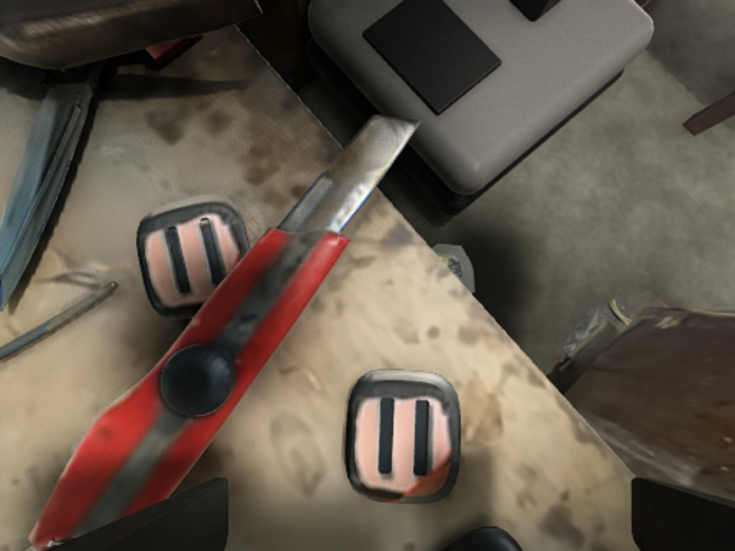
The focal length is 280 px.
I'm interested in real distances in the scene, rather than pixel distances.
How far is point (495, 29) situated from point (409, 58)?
0.539 feet

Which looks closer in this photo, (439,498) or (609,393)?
(439,498)

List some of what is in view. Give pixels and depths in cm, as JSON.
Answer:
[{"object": "red-handled scissors", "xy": [61, 118], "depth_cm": 10.8}, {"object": "red cutter knife", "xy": [204, 358], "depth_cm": 8.7}, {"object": "thin metal rod", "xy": [85, 303], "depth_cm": 10.6}]

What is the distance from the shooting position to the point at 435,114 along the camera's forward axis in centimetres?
47.7

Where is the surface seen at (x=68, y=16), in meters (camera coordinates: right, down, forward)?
(-0.094, -0.081, 0.089)

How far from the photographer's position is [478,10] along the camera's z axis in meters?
0.500

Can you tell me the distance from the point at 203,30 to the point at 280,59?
25.15 inches

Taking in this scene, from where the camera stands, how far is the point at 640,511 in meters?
0.061

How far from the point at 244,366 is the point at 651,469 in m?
0.478

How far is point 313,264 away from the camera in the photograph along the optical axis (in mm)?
98

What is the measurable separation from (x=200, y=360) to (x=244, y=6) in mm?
113

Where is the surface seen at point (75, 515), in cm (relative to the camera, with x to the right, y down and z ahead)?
(-9.3, 7.7, 9.0)

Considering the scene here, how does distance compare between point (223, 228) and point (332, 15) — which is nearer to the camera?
point (223, 228)

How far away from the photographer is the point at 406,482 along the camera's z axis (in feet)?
0.325

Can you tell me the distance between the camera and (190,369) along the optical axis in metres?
0.086

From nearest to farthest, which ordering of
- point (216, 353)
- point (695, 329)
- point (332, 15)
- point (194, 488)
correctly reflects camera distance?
point (194, 488) < point (216, 353) < point (695, 329) < point (332, 15)

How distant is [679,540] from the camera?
5.3 centimetres

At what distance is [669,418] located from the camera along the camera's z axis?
35.8cm
